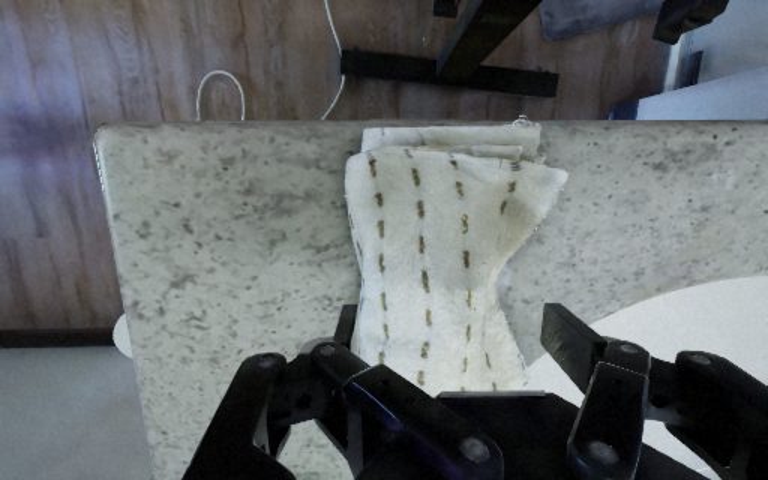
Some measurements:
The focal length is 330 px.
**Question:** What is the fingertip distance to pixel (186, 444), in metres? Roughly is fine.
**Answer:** My estimate: 0.22m.

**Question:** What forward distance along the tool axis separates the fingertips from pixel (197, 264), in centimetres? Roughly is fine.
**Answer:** I'd say 4cm.

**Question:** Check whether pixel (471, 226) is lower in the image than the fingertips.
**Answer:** No.

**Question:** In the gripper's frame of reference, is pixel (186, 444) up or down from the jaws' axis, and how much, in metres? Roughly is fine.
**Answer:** Move 0.12m down.

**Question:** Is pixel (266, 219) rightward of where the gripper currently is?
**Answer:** No

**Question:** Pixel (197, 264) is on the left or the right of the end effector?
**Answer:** Pixel (197, 264)? left.

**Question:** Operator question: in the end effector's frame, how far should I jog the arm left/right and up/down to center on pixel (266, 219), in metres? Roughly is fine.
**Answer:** Shift 0.10m to the left and 0.04m up.

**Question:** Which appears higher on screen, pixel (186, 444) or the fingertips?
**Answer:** The fingertips are higher in the image.

